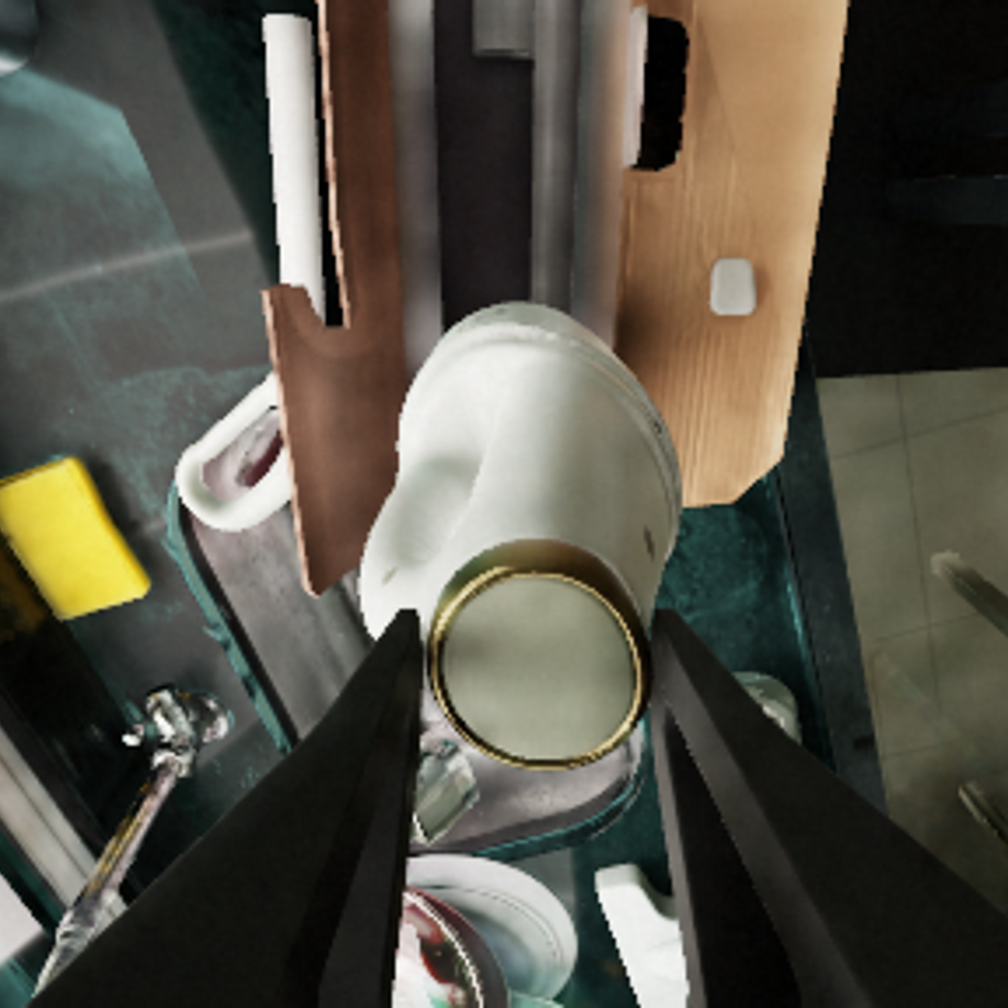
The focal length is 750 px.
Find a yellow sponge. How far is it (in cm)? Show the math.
Position in the image: (82, 544)
Endpoints: (28, 473), (104, 605)
Span in pixels = √((104 − 28)² + (605 − 473)²) = 152 px
Actual span ≈ 11.0 cm
Depth = focal length × actual span / span in pixels = 750 × 11.0 / 152 = 54.3 cm
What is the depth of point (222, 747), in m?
0.642
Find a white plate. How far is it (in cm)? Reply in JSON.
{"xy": [502, 901], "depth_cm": 69.0}
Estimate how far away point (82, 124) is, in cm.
46.3
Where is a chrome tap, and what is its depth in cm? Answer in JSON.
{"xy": [190, 726], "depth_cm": 60.0}
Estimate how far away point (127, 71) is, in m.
0.452
